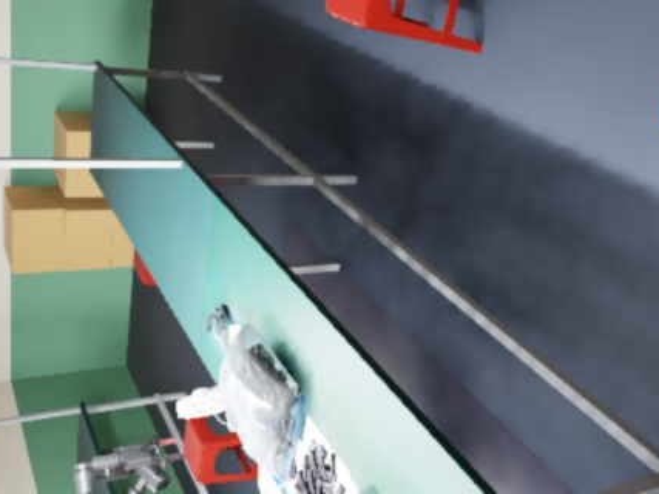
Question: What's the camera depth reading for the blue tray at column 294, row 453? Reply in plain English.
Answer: The distance between the lens and the blue tray at column 294, row 453 is 2.22 m.

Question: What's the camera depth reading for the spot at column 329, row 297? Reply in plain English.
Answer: The distance between the lens and the spot at column 329, row 297 is 3.53 m.

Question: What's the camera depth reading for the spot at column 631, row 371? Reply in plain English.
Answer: The distance between the lens and the spot at column 631, row 371 is 2.05 m.

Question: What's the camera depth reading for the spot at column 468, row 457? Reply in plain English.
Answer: The distance between the lens and the spot at column 468, row 457 is 2.69 m.

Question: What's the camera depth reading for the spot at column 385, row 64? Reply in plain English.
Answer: The distance between the lens and the spot at column 385, row 64 is 3.03 m.

